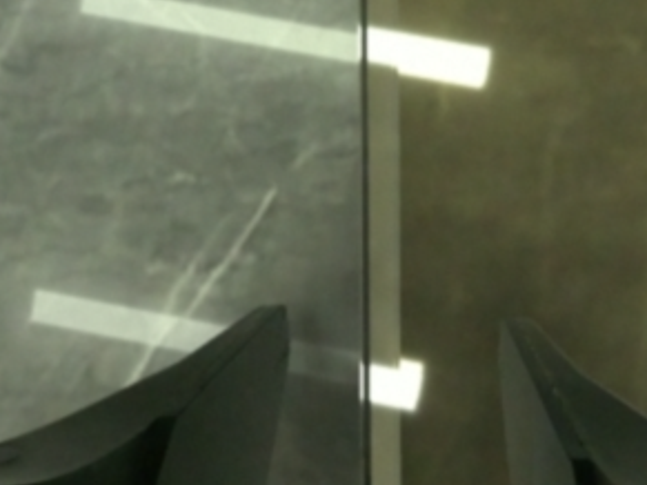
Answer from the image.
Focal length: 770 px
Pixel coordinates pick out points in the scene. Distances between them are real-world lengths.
Question: Now find how far point x=163, y=352 is from point x=52, y=61. Roughly is fine.
Answer: 7 cm.

Question: Let me know the depth of point x=163, y=352. Roughly is fine.
Answer: 18 cm.

Question: Distance of point x=563, y=457 from the lens? Roughly is fine.
Answer: 9 cm.

Question: Could you check which is nearer to the camera, point x=25, y=156 or point x=563, y=481?
Answer: Point x=563, y=481.

Question: Not the pixel distance, the real one: how far is point x=25, y=156 from point x=163, y=127? Roughly is fine.
Answer: 3 cm.

